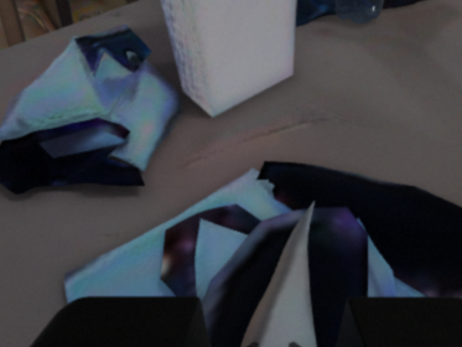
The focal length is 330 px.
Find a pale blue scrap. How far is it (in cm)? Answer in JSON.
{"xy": [196, 267], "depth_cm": 20.2}
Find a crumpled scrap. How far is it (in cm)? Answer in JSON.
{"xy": [135, 103], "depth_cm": 31.1}
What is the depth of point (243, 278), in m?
0.195
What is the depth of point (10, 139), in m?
0.280
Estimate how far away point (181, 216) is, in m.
0.234
